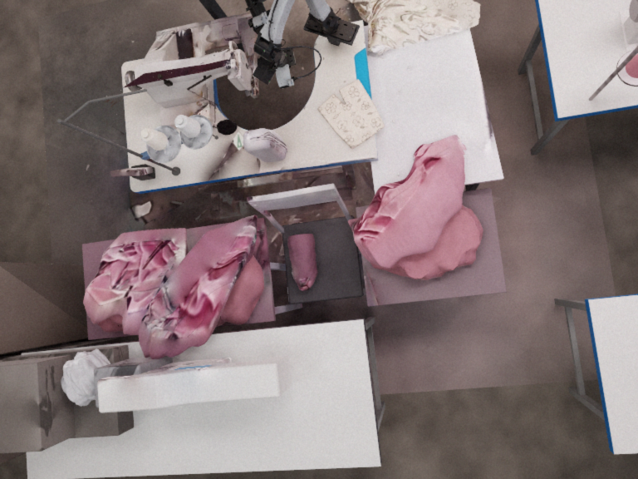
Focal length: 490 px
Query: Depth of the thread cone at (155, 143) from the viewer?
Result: 1.75 meters.
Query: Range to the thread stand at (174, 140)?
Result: 1.84 meters.
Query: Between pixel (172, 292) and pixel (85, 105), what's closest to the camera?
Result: Pixel (85, 105).
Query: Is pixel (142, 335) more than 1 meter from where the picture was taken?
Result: Yes.
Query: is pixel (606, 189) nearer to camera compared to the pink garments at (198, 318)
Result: No.
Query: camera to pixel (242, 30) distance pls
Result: 2.10 meters.
